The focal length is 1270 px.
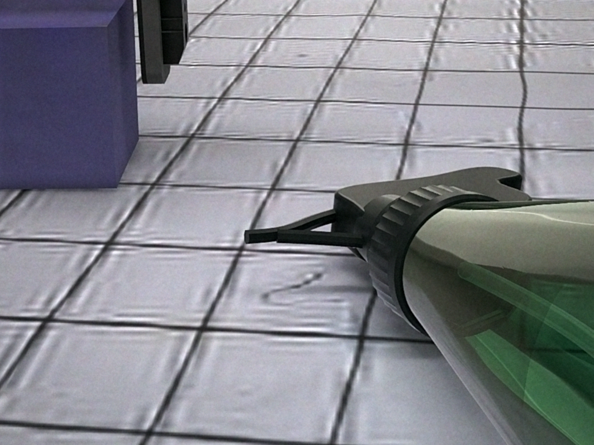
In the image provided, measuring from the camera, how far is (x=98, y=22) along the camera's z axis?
38.5cm

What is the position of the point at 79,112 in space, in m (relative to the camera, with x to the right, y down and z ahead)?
(-0.067, -0.034, 0.390)

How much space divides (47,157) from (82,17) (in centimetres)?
4.5

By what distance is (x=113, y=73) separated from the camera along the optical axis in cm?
39.2

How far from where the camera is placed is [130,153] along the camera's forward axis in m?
0.428

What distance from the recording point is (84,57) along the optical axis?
0.383 meters

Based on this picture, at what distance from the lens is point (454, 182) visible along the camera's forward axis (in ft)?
1.152

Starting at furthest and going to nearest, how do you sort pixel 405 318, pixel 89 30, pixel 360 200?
pixel 89 30
pixel 360 200
pixel 405 318

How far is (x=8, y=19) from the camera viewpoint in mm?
391

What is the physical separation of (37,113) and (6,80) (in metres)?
0.013

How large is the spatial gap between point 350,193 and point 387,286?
50 mm

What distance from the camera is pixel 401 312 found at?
286mm

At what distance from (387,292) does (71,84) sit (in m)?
0.144

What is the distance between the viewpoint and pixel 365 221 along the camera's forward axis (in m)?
0.318

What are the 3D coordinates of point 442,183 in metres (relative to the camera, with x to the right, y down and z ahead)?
(0.040, -0.011, 0.350)

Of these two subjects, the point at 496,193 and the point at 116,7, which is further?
the point at 116,7

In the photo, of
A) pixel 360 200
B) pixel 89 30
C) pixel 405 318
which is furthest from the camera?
pixel 89 30

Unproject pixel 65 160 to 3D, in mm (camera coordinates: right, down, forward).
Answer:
(-72, -19, 397)

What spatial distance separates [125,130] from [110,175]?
2.4cm

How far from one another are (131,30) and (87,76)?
0.143ft

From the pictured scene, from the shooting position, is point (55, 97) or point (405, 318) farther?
point (55, 97)

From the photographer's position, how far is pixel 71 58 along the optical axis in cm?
38.4

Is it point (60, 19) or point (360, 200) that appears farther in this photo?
point (60, 19)
